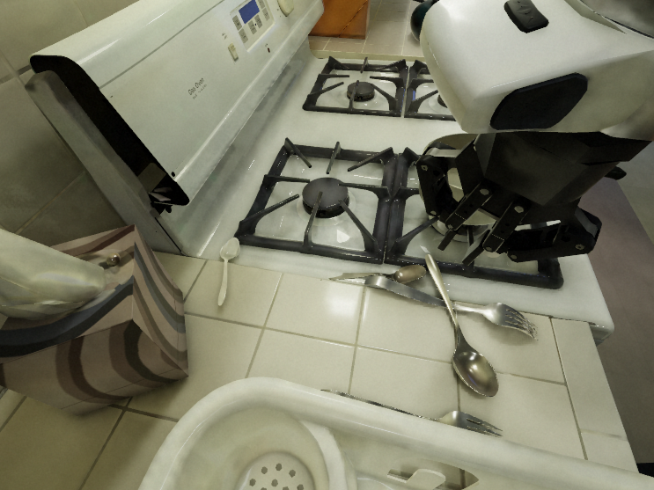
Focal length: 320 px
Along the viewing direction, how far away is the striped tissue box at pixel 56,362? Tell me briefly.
Roughly 24.5 centimetres.

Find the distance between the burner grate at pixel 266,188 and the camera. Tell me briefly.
It's roughly 55.1 centimetres from the lens.

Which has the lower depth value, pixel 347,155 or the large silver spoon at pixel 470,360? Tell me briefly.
The large silver spoon at pixel 470,360 is nearer the lens.

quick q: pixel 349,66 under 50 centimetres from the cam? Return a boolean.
false

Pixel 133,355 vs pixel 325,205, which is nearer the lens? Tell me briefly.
Going with pixel 133,355.

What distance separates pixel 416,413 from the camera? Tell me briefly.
It's roughly 31.4 centimetres from the lens.

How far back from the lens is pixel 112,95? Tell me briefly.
Roughly 29.1 centimetres.

